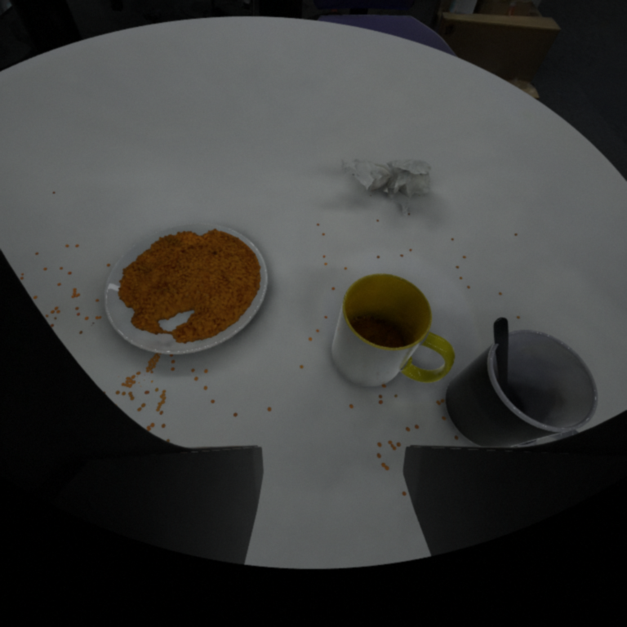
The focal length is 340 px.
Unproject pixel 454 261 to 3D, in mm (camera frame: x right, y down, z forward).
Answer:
(195, -72, 471)

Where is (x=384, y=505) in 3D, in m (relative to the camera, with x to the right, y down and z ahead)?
(0.067, 0.180, 0.318)

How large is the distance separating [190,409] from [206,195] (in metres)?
0.318

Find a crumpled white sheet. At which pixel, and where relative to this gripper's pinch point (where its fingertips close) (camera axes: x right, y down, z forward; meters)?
(409, 179), offset (0.139, -0.252, 0.401)

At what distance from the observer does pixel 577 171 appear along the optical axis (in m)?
0.589

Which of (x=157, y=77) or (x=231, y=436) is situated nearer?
(x=231, y=436)

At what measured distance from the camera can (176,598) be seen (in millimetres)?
15

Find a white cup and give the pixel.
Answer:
[375,348]

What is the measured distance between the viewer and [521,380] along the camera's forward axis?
1.169ft

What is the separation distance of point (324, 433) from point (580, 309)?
37.3 cm

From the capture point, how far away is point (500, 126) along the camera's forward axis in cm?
64.4

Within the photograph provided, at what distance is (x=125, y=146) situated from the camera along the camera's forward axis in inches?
21.73

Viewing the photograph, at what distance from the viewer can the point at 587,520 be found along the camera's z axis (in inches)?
0.53

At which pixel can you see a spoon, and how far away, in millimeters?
(503,362), 305 millimeters

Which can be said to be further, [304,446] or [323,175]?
[323,175]

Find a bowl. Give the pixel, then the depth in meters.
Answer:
(123,313), 0.387 meters

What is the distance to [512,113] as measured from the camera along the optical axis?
0.670 meters

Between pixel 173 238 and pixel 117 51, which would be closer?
pixel 173 238

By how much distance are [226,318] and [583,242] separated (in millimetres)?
524

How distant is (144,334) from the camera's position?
0.377 m

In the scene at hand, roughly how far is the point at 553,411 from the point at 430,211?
321 mm
